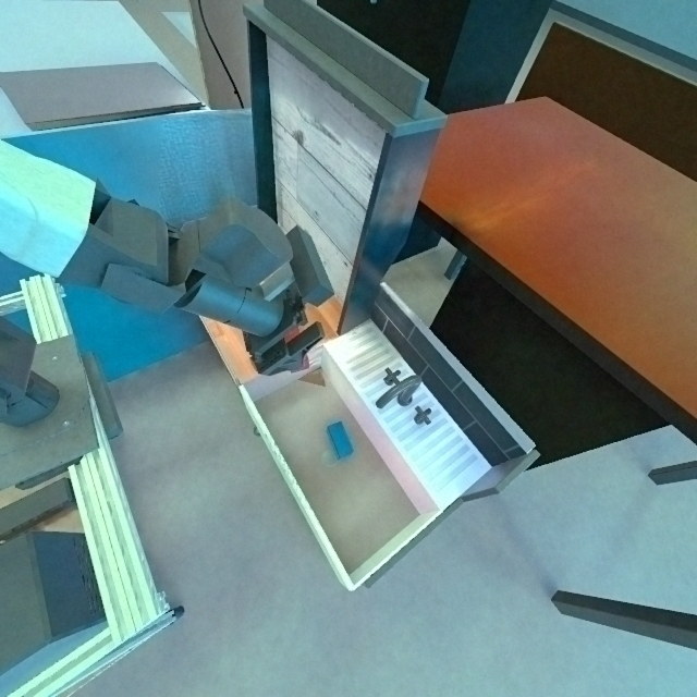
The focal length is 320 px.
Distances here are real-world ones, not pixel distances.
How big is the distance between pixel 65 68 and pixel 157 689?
1349 mm

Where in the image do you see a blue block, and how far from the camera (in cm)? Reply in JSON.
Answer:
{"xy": [345, 451], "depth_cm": 56.1}

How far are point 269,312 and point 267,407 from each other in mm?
308

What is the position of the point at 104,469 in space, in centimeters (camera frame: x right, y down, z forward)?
(-29.9, 14.9, 38.7)

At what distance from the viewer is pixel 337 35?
356 mm

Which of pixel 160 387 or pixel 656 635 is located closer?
pixel 656 635

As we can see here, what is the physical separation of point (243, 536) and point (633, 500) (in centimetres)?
127.7

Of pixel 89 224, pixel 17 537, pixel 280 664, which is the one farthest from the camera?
pixel 280 664

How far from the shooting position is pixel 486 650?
81.5 cm

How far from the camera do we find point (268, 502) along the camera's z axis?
3.030ft

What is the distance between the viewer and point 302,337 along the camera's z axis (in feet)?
1.248

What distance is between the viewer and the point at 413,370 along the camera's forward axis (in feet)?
1.944

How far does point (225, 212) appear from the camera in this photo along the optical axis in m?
0.258

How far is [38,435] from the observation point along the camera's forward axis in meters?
0.387

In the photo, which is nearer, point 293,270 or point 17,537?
point 293,270

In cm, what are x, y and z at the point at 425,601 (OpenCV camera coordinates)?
(20.7, 68.3, 85.1)

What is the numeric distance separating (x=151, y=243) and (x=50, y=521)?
0.811 m

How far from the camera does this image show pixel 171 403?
1.035 meters
